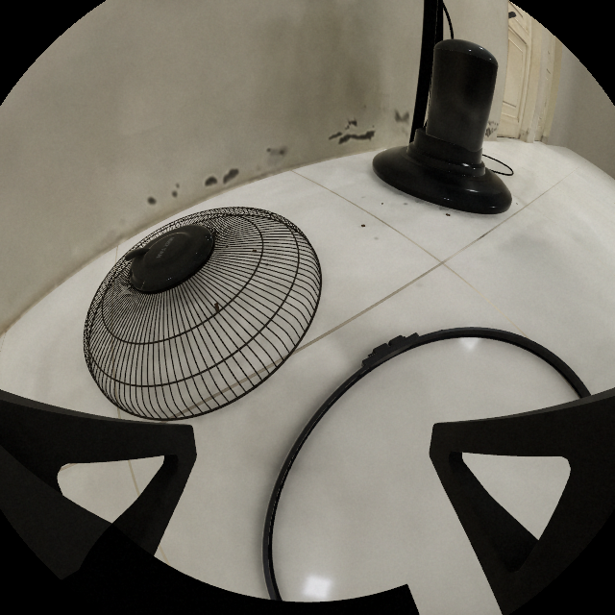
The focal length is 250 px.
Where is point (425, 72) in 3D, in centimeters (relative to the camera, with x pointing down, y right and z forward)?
(-43.4, 21.7, 28.7)

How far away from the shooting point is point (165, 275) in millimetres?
208

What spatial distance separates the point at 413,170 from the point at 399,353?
34.3 centimetres

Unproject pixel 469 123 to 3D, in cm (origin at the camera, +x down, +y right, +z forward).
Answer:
(-30.8, 27.1, 28.3)

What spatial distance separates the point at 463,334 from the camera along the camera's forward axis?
0.21 metres

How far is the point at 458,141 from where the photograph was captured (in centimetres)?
31.7

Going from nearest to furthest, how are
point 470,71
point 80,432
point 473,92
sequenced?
1. point 80,432
2. point 470,71
3. point 473,92

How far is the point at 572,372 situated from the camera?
147 millimetres

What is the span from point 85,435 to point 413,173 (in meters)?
0.48

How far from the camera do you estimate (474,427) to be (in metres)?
0.06

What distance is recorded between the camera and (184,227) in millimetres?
261

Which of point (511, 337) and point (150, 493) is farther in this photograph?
point (511, 337)

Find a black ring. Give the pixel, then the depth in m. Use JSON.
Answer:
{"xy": [487, 333], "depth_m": 0.200}

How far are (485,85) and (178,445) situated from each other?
54.1cm

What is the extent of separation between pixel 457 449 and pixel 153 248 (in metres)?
0.30

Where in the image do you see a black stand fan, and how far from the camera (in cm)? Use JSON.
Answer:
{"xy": [480, 190], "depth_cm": 33.0}

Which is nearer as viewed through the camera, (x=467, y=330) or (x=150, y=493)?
(x=150, y=493)

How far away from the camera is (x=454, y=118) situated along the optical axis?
0.29 meters

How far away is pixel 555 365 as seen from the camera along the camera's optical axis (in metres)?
0.17
